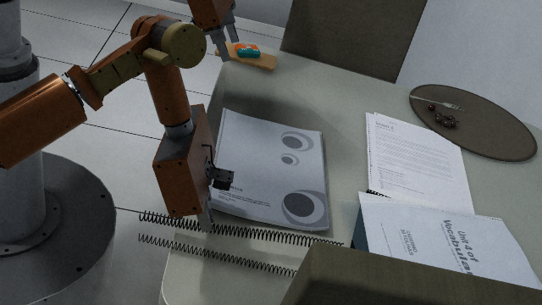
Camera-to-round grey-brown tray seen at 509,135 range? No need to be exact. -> 4 ft
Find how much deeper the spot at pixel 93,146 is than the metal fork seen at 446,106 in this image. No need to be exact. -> 2 ft
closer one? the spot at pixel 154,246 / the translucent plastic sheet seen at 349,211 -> the translucent plastic sheet seen at 349,211
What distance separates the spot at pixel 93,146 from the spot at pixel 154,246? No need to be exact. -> 2 ft
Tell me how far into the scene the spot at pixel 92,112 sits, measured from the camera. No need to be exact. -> 7 ft
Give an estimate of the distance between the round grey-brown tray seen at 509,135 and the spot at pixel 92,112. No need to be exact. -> 5 ft
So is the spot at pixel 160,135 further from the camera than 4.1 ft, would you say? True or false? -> true
